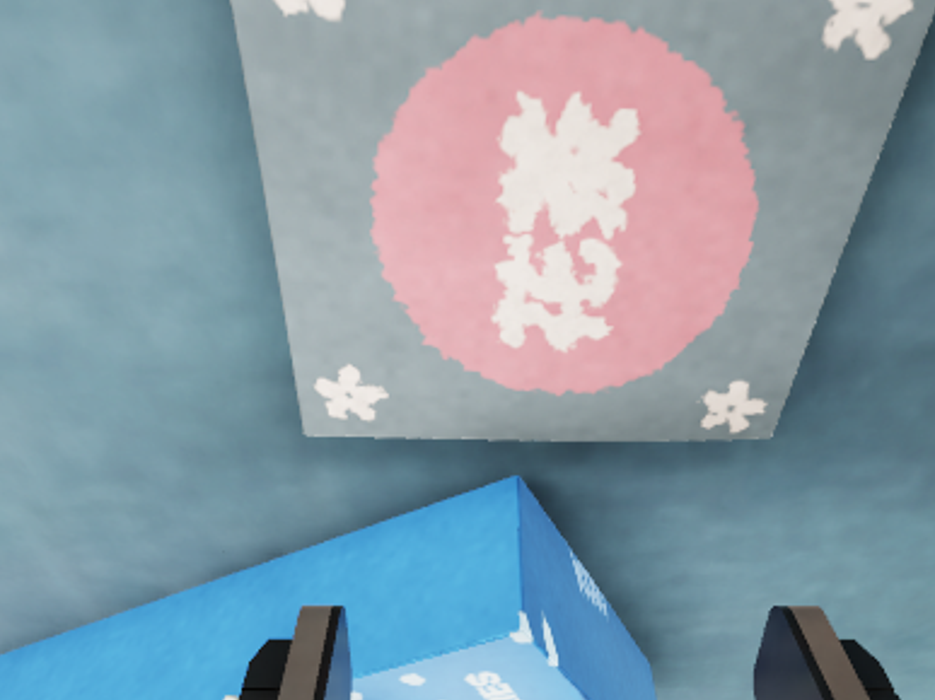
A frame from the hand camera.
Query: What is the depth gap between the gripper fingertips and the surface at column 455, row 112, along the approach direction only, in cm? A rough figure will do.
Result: 3
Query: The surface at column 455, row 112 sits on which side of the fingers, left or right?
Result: left
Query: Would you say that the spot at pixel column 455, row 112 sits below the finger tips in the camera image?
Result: no
